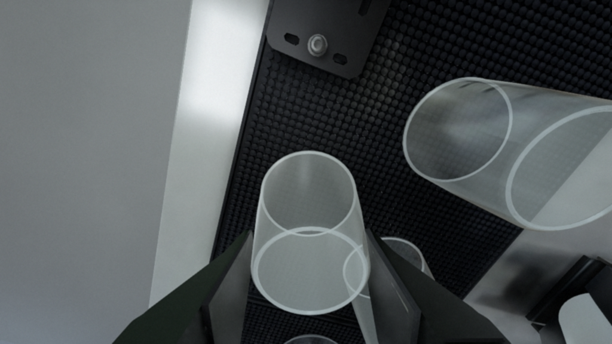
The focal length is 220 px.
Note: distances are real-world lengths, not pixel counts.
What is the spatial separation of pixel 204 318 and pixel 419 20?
222 millimetres

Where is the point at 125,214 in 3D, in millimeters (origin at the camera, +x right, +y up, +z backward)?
(-960, -224, -1173)

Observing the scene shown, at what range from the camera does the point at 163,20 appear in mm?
845

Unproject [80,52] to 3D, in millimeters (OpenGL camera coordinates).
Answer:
(-910, 483, -888)

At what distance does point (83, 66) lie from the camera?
90.8 cm

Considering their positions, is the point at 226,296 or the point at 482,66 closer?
the point at 226,296

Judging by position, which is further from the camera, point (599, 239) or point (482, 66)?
point (599, 239)

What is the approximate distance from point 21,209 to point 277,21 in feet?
6.018

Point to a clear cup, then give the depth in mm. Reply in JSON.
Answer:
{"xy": [319, 200], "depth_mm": 128}

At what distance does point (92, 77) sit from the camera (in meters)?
0.924

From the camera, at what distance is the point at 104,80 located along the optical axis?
3.044 ft

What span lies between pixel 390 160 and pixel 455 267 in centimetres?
15.3

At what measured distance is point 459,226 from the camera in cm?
22.5

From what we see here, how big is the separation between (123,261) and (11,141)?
0.779 m

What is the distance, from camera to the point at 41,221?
3.916 ft

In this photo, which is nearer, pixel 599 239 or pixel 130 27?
pixel 599 239

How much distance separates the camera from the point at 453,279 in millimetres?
254

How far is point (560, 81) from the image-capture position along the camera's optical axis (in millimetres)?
177
